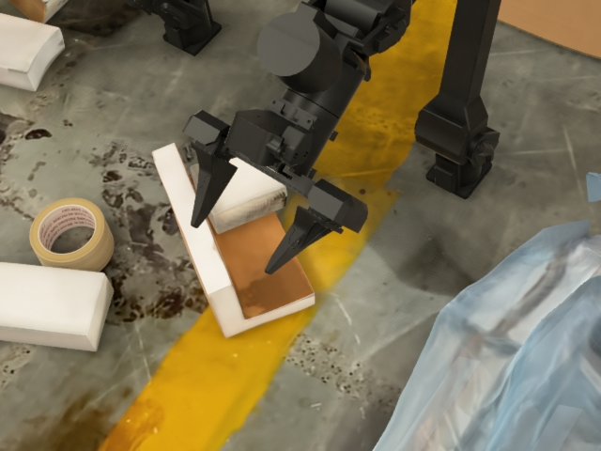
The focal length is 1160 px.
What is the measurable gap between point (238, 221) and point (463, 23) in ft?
1.24

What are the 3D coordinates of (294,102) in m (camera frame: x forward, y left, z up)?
(1.054, 0.006, 0.111)

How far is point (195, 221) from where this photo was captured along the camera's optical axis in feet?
3.60

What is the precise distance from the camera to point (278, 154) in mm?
994

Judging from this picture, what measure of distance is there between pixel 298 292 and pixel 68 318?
0.920ft

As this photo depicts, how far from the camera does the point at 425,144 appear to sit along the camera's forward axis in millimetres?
1417

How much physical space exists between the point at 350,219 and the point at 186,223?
0.39 meters

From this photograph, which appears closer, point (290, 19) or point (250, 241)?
point (290, 19)

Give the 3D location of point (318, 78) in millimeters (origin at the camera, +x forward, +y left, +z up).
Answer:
(1003, -16, 127)

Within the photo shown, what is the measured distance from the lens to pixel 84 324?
1399 millimetres

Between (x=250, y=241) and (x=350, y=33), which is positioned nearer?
(x=350, y=33)

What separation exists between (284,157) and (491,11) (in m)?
0.41

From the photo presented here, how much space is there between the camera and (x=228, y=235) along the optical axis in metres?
1.47

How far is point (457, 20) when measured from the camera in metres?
1.31

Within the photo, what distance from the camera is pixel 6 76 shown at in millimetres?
1666

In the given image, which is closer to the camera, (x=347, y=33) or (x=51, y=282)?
(x=347, y=33)

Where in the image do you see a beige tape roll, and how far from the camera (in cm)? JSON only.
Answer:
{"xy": [68, 209], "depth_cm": 150.4}

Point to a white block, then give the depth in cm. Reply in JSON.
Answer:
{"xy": [37, 302], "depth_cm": 142.2}

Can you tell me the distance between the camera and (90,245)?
1.46 m
